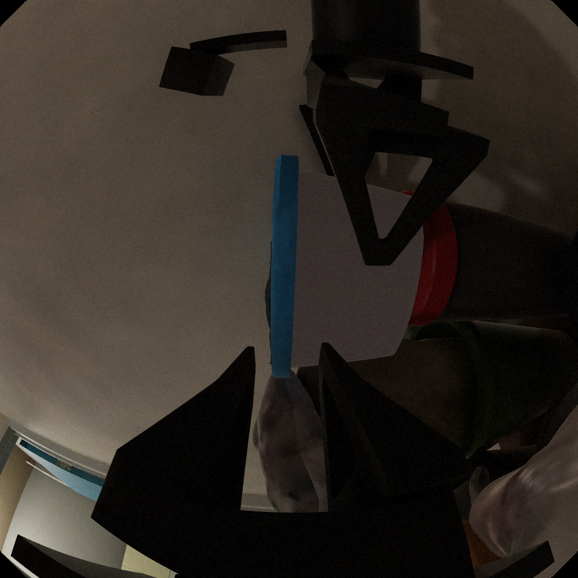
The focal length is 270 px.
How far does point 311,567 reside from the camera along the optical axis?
26 millimetres

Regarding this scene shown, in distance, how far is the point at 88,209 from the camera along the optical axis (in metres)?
0.22

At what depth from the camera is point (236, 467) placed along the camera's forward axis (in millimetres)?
82

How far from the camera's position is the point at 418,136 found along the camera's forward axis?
0.260 feet

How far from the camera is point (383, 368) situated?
0.21 metres

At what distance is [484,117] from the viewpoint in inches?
6.66

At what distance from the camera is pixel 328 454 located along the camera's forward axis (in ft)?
0.28

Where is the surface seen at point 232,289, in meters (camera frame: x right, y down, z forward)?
(-0.059, 0.001, 0.275)

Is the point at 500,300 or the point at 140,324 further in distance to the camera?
the point at 140,324

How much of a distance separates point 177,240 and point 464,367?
0.29m

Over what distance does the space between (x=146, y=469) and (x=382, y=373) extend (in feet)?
0.68

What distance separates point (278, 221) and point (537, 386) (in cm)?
27.2

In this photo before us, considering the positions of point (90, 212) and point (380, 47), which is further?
point (90, 212)

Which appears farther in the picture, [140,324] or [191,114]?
[140,324]

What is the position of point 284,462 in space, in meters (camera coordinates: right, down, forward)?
(-0.003, 0.128, 0.171)

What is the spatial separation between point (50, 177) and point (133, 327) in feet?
0.71

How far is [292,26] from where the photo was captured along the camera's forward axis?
0.14 m
